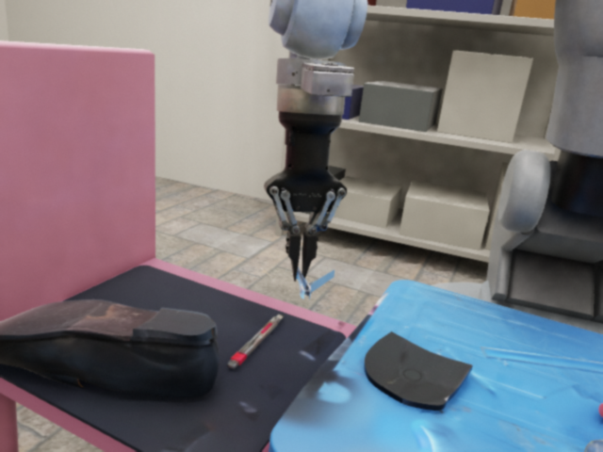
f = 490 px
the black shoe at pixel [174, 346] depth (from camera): 0.49 meters
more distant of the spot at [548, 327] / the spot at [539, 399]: The spot at [548, 327]
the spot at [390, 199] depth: 2.01 meters
